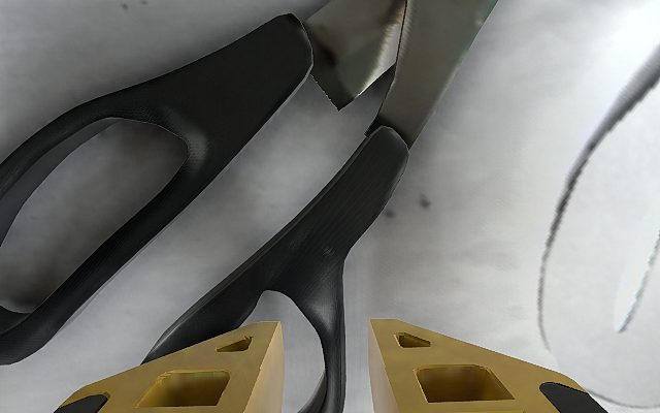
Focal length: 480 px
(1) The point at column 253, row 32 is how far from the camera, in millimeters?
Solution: About 80mm.
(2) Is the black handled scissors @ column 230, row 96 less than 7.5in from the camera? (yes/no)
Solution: yes
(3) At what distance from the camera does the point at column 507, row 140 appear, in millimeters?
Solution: Somewhere near 95mm.
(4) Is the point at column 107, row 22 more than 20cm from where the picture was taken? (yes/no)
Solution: no
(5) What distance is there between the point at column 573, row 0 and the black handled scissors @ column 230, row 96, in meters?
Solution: Somewhere around 0.065m.
